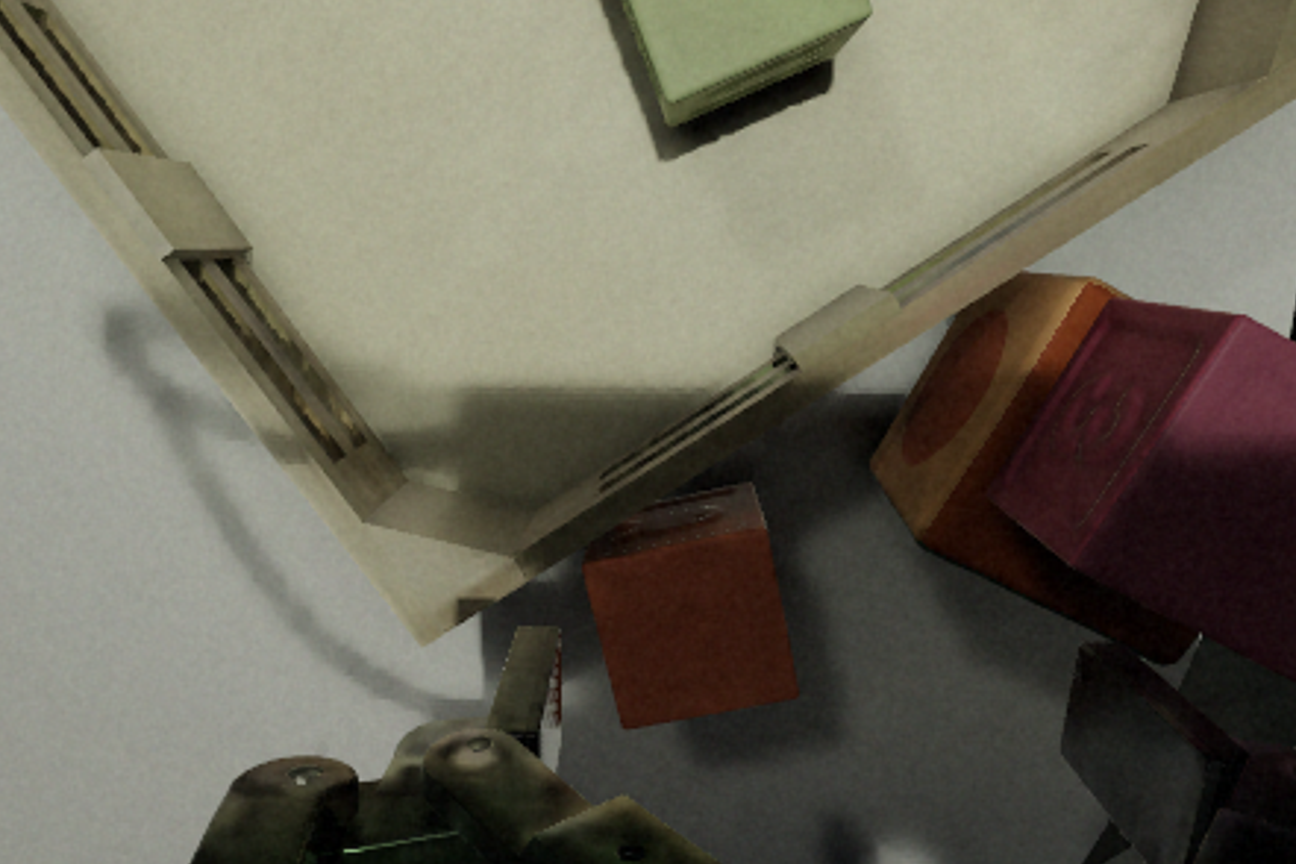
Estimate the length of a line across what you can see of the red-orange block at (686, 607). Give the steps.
Actual size ≈ 5.2 cm
Endpoints: (597, 625), (778, 589)
Size in the image = √((778 − 597)² + (625 − 589)²) = 185 px
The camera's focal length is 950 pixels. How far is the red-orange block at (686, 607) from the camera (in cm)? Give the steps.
Distance from the camera = focal length × actual size / size in the image = 950 × 5.2 / 185 = 26.7 cm
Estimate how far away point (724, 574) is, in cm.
26.6
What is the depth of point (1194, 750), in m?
0.123
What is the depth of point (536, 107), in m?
0.279
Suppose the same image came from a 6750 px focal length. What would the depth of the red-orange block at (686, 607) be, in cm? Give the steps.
Distance from the camera = focal length × actual size / size in the image = 6750 × 5.2 / 185 = 189.7 cm
